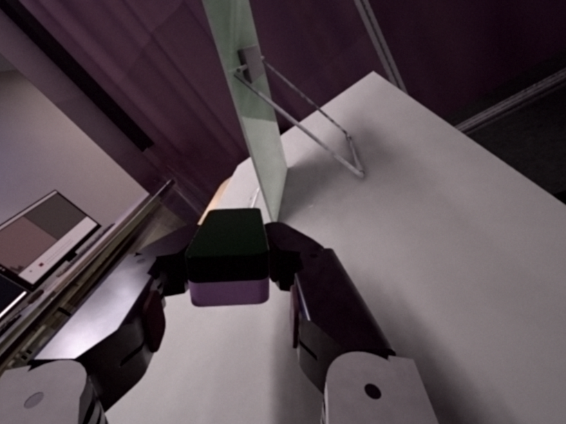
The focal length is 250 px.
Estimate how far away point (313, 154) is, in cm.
51.8
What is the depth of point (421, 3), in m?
1.175
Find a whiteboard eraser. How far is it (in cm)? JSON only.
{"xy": [240, 242], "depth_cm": 15.6}
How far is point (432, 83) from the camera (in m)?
1.354
